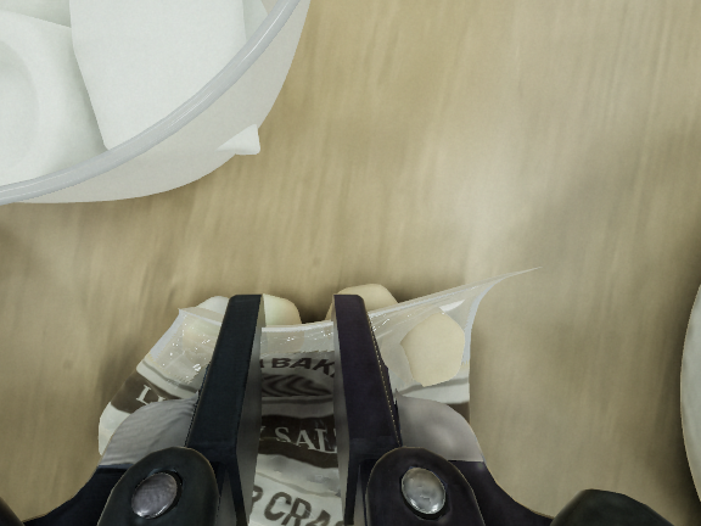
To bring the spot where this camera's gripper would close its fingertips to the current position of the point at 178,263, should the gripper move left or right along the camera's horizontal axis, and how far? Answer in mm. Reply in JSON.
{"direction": "left", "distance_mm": 36}

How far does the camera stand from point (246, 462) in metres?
0.054

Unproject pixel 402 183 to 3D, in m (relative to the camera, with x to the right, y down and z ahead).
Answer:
(0.014, -0.022, 0.104)

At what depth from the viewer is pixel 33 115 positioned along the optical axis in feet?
0.183

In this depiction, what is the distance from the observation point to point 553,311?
109 millimetres

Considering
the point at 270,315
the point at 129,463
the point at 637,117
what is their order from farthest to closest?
the point at 637,117, the point at 270,315, the point at 129,463

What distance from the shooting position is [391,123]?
0.104 m

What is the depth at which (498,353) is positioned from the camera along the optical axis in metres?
0.107

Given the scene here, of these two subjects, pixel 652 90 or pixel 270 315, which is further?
pixel 652 90

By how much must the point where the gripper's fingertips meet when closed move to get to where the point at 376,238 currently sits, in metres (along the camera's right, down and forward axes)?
(0.019, -0.022, 0.020)

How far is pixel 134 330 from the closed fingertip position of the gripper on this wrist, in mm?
50

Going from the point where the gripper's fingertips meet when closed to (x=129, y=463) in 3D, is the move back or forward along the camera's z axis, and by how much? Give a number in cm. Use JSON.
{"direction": "back", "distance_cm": 3.9}

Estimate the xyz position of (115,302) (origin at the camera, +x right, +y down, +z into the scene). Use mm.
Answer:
(-66, 11, 93)

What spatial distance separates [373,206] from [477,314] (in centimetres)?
4.2

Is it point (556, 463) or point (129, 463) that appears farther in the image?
point (556, 463)

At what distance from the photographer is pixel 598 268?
0.363 feet

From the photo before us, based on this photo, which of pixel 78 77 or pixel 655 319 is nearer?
pixel 78 77

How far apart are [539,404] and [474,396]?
0.019 m

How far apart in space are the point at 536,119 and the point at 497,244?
0.120 ft

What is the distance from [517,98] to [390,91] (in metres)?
0.036

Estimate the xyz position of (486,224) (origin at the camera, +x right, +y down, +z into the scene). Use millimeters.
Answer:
(37, -11, 107)

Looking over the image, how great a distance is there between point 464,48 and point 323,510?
0.417 ft

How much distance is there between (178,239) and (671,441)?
14.9cm

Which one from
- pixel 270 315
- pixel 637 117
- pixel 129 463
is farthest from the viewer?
pixel 637 117

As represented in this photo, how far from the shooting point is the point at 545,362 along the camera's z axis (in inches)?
4.27

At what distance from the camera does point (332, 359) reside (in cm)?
7.5

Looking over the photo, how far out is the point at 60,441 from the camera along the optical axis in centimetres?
9.1
